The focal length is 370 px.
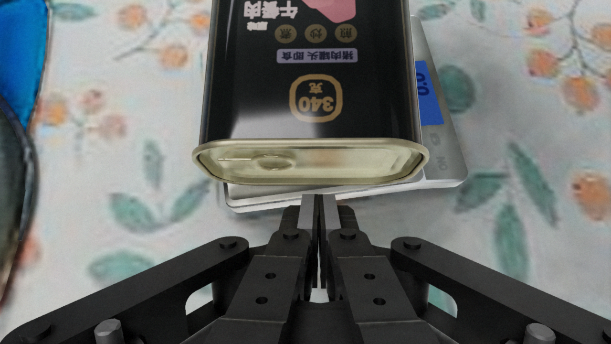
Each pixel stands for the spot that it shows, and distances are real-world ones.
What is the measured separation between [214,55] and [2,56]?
172mm

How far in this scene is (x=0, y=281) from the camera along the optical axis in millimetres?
185

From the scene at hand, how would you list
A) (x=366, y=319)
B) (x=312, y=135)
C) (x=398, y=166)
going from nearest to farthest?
(x=366, y=319) → (x=312, y=135) → (x=398, y=166)

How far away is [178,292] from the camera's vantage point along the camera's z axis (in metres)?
0.090

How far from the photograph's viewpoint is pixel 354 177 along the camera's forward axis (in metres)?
0.184

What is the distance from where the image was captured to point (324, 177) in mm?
181

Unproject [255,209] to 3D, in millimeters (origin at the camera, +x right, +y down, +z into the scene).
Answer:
(-26, 20, 196)

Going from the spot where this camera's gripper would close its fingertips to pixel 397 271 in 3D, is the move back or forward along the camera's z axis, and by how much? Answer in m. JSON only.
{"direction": "back", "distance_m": 0.049}

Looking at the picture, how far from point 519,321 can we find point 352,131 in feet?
0.256

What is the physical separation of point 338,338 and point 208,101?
10.4 cm

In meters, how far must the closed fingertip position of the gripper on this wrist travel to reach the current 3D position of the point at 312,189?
0.036

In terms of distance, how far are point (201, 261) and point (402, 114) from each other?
0.087 m

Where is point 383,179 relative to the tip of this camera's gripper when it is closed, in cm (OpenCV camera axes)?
(3.3, -1.7, 2.9)

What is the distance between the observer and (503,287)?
0.283 feet

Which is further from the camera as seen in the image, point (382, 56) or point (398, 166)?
point (398, 166)

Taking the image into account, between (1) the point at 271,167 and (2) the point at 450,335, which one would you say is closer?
(2) the point at 450,335

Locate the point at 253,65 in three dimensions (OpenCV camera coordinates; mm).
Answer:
(-20, -41, 143)

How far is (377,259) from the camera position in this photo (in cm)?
9.0

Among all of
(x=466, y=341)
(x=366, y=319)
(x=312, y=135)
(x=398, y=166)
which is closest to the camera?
(x=366, y=319)

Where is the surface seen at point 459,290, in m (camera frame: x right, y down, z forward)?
(0.037, 0.028, 0.089)

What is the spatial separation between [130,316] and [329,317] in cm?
4.4

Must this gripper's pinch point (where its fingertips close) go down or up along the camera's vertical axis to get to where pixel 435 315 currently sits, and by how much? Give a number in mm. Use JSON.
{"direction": "down", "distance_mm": 21}

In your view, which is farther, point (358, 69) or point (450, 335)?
point (358, 69)

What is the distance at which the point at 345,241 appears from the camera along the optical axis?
0.110 meters

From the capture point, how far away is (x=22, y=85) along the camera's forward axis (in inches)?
8.77

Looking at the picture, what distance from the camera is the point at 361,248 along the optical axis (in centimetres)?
10.5

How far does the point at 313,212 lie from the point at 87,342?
0.254 ft
